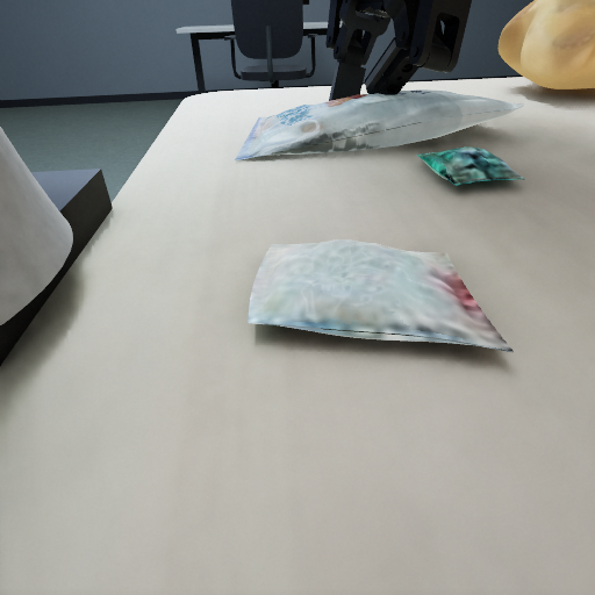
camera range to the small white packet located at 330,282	118 mm.
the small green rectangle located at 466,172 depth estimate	208 mm.
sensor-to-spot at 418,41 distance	224 mm.
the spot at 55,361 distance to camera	111 mm.
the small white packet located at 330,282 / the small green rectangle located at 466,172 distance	131 mm.
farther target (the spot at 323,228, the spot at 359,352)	The spot at 323,228.
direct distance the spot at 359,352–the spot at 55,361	81 mm.
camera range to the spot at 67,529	75 mm.
